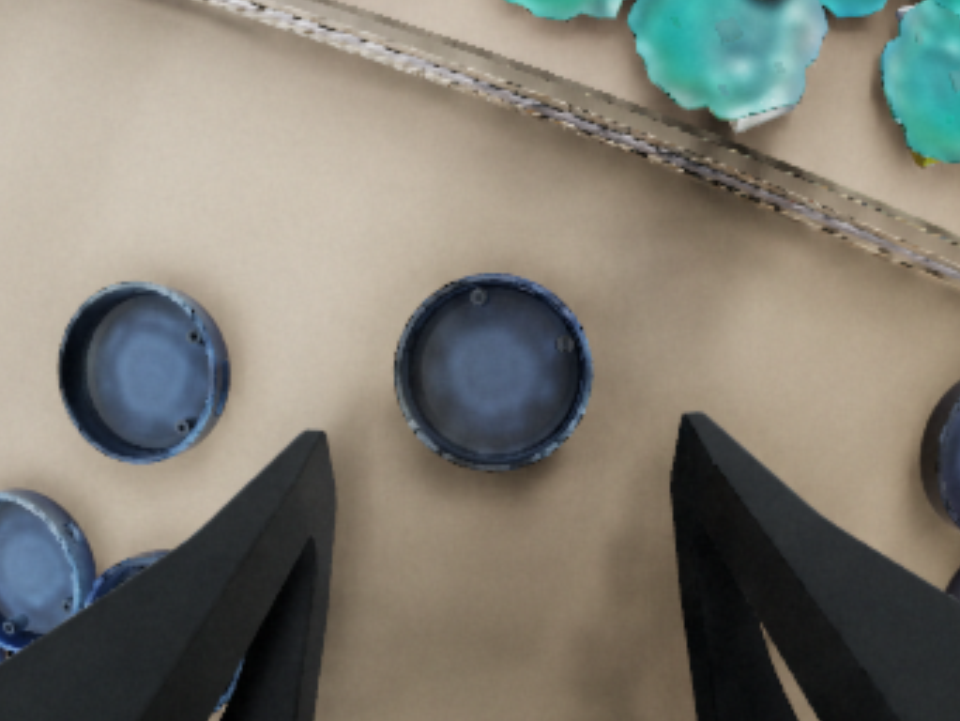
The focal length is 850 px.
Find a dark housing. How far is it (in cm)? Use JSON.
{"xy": [519, 361], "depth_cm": 13.3}
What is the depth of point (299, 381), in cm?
13.7
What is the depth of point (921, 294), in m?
0.134
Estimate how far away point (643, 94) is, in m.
0.116
